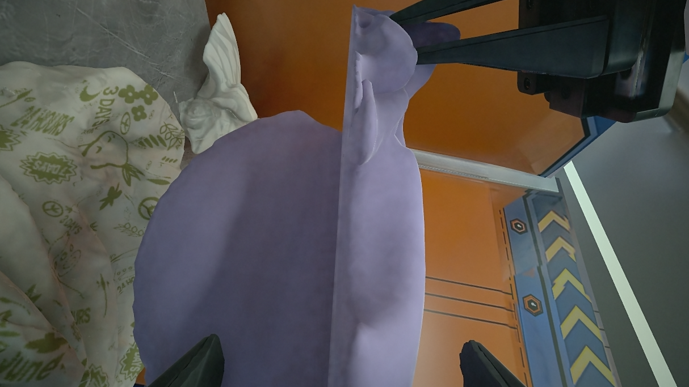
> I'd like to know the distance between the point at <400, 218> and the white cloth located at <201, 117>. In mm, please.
My estimate is 522mm.
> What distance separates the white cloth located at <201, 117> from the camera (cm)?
That's 53.2cm.
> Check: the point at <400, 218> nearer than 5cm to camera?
No.
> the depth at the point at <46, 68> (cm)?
Estimated at 26.4cm.
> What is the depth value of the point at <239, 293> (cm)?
Its depth is about 14.3cm.
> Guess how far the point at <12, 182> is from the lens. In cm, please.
It's 21.1cm away.
